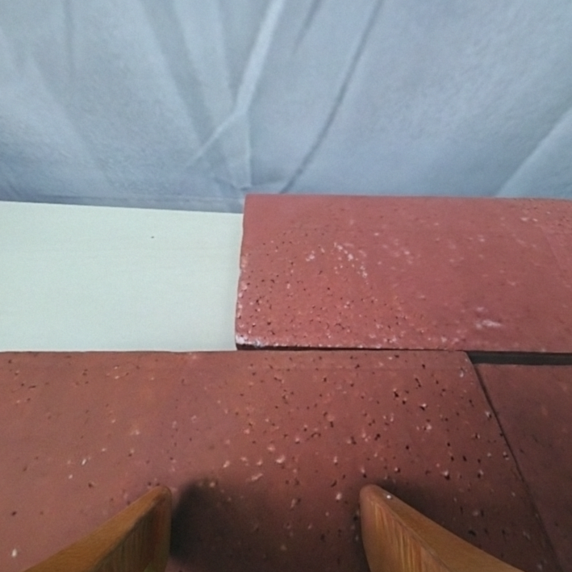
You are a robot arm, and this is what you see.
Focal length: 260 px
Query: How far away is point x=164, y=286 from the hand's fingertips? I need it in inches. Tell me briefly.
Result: Approximately 6.6 in.
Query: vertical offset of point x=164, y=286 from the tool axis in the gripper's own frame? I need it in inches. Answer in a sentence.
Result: It's 3.8 in up.
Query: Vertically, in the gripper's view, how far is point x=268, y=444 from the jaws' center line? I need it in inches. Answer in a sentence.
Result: Go 0.6 in up.
